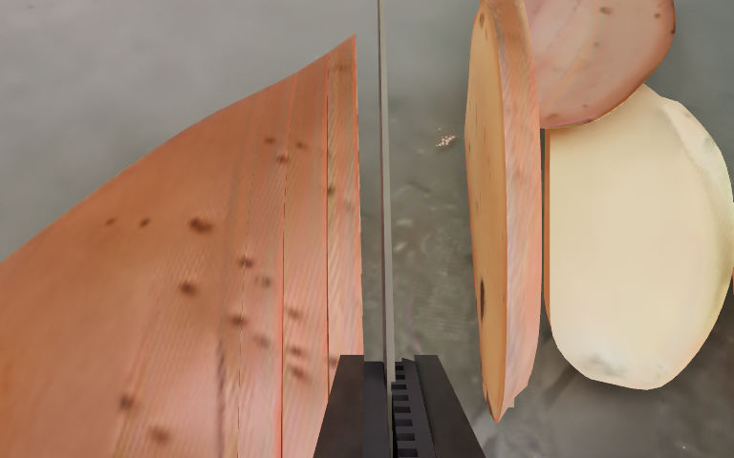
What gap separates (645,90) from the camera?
0.884 feet

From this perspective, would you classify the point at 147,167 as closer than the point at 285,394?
No

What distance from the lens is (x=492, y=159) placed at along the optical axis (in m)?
0.20

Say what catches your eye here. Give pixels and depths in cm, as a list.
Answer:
- black handled bread knife [383, 85]: 13.6 cm

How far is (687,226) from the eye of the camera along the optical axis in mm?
227

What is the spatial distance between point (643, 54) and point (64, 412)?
0.23 m

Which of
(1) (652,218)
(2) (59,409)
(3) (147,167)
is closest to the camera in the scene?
(2) (59,409)

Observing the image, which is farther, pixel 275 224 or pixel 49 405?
pixel 275 224

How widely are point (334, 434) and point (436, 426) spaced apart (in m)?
0.01

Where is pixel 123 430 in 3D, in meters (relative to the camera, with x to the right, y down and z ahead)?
(-0.047, 0.039, 0.136)

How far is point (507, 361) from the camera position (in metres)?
0.17

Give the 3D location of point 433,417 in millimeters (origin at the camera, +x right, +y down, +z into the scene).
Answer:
(8, 22, 83)

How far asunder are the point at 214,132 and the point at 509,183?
0.258 ft

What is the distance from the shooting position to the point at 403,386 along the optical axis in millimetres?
94

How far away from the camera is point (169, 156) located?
0.602 feet

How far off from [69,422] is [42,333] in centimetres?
2.0

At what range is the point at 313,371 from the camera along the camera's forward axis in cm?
15.2

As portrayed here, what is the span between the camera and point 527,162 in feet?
0.60
